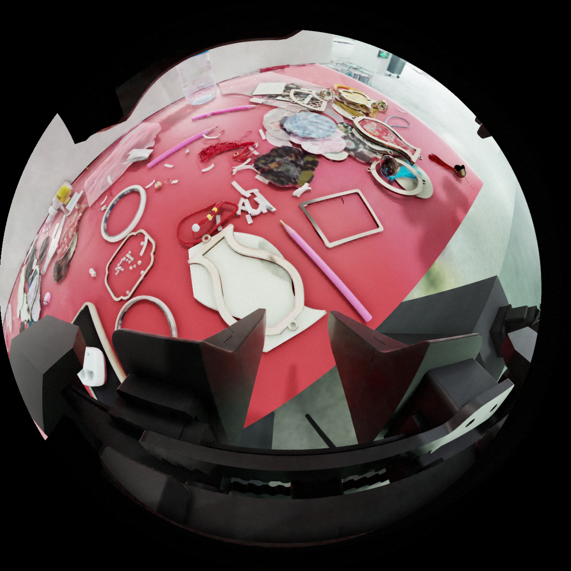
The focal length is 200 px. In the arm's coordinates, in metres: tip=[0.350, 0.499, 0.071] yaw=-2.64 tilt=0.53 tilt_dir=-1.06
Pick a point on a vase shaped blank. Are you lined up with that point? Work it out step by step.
Vase shaped blank: at (244, 293)
Where the gripper would land: (291, 321)
Error right in the picture ≈ -0.043 m
Error up in the picture ≈ 0.023 m
Picture right, in the arm's axes = (cos(yaw), sin(yaw)) = (cos(-2.64), sin(-2.64)) = (-0.877, -0.481)
Picture up, in the arm's axes = (-sin(yaw), cos(yaw)) = (0.481, -0.877)
Move = error right · picture right + error up · picture up = -0.043 · (-0.877, -0.481) + 0.023 · (0.481, -0.877) = (0.049, 0.001) m
Goal = tip + move = (0.350, 0.499) + (0.049, 0.001) = (0.399, 0.500) m
Length of the move = √(0.049² + 0.001²) = 0.049 m
Lined up (within 0.02 m)? 0.049 ≥ 0.02, so no
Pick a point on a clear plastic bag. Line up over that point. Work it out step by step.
Clear plastic bag: at (99, 179)
Where the gripper would land: (291, 321)
Error right in the picture ≈ -0.366 m
Error up in the picture ≈ 0.222 m
Picture right, in the arm's axes = (cos(yaw), sin(yaw)) = (cos(-2.64), sin(-2.64)) = (-0.877, -0.481)
Picture up, in the arm's axes = (-sin(yaw), cos(yaw)) = (0.481, -0.877)
Move = error right · picture right + error up · picture up = -0.366 · (-0.877, -0.481) + 0.222 · (0.481, -0.877) = (0.428, -0.019) m
Goal = tip + move = (0.350, 0.499) + (0.428, -0.019) = (0.778, 0.480) m
Length of the move = √(0.428² + (-0.019)²) = 0.428 m
Lined up to begin with (within 0.02 m)? 0.428 ≥ 0.02, so no
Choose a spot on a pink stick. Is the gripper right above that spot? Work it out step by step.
Pink stick: at (183, 143)
Where the gripper would land: (291, 321)
Error right in the picture ≈ -0.173 m
Error up in the picture ≈ 0.249 m
Picture right, in the arm's axes = (cos(yaw), sin(yaw)) = (cos(-2.64), sin(-2.64)) = (-0.877, -0.481)
Picture up, in the arm's axes = (-sin(yaw), cos(yaw)) = (0.481, -0.877)
Move = error right · picture right + error up · picture up = -0.173 · (-0.877, -0.481) + 0.249 · (0.481, -0.877) = (0.271, -0.135) m
Goal = tip + move = (0.350, 0.499) + (0.271, -0.135) = (0.621, 0.364) m
Length of the move = √(0.271² + (-0.135)²) = 0.303 m
Lined up (within 0.02 m)? 0.303 ≥ 0.02, so no
